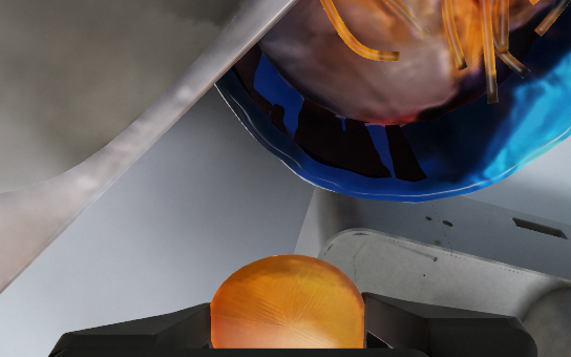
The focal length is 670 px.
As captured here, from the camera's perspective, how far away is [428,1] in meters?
0.593

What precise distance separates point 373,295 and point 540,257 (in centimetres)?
74.3

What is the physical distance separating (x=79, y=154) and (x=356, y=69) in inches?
17.84

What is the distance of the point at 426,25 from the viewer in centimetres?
60.7

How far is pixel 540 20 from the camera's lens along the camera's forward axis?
652 millimetres

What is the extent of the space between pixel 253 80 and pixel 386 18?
5.25 inches

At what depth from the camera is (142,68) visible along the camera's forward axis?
22.8cm

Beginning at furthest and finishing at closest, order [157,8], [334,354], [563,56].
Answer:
[563,56]
[157,8]
[334,354]

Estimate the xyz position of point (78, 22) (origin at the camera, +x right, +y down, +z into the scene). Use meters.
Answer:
(-0.069, -0.052, 0.223)

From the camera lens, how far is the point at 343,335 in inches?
7.59

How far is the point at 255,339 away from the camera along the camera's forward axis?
0.633ft

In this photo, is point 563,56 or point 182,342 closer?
point 182,342

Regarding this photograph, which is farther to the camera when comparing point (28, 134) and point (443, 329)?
point (28, 134)

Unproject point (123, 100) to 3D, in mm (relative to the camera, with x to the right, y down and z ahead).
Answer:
(-56, -27, 233)

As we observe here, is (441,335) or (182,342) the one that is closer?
(441,335)

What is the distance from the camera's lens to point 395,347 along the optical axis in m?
0.151

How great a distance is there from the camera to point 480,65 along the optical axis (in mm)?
663

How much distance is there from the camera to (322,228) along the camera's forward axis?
846mm

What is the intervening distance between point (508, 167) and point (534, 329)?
31.2 cm

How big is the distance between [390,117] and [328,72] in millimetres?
84

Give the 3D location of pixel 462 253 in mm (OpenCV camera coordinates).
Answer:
(212, 90, 810)

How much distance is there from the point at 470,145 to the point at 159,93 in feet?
1.507

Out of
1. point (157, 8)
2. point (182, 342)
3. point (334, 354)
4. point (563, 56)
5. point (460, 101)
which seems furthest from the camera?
point (460, 101)
